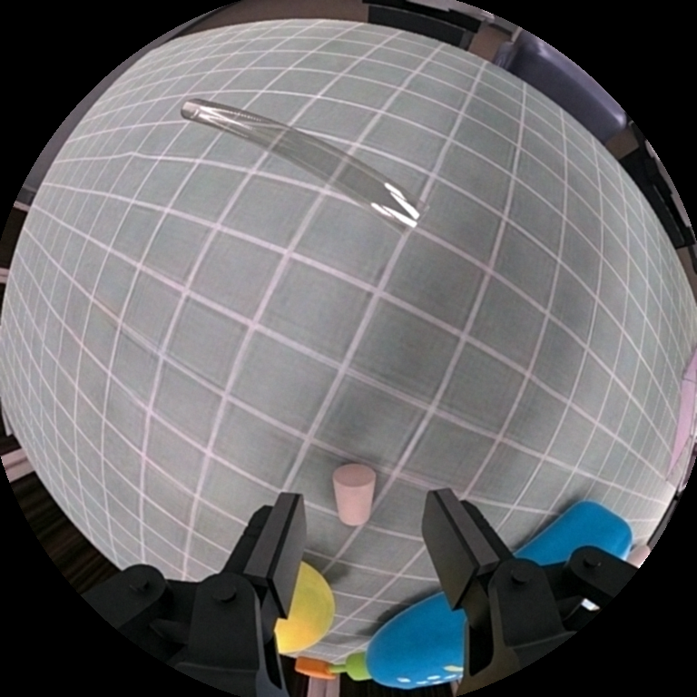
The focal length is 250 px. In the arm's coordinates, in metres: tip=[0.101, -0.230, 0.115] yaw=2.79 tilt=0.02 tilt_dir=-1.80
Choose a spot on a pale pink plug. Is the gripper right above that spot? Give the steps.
Pale pink plug: at (351, 488)
Spot straight below the gripper: (360, 459)
Gap right in the image ≈ -0.004 m
Gap up in the image ≈ -0.004 m
Image right, in the arm's axes = (cos(yaw), sin(yaw)) = (cos(2.79), sin(2.79)) = (-0.939, 0.344)
Image up, in the arm's axes = (-sin(yaw), cos(yaw)) = (-0.344, -0.939)
Move = gap right × image right + gap up × image up = -0.004 × (-0.939, 0.344) + (-0.004) × (-0.344, -0.939) = (0.005, 0.002) m
Target = tip + move = (0.101, -0.230) + (0.005, 0.002) = (0.106, -0.228) m
Distance to move = √(0.005² + 0.002²) = 0.005 m
Lined up (within 0.02 m)? 0.005 < 0.02, so yes
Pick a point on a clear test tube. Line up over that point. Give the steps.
Clear test tube: at (276, 134)
Spot straight below the gripper: (360, 459)
Gap right in the image ≈ -0.043 m
Gap up in the image ≈ 0.163 m
Image right, in the arm's axes = (cos(yaw), sin(yaw)) = (cos(2.79), sin(2.79)) = (-0.939, 0.344)
Image up, in the arm's axes = (-sin(yaw), cos(yaw)) = (-0.344, -0.939)
Move = gap right × image right + gap up × image up = -0.043 × (-0.939, 0.344) + 0.163 × (-0.344, -0.939) = (-0.016, -0.168) m
Target = tip + move = (0.101, -0.230) + (-0.016, -0.168) = (0.085, -0.398) m
Distance to move = √((-0.016)² + (-0.168)²) = 0.169 m
Lined up before moving (within 0.02 m)? 0.169 ≥ 0.02, so no
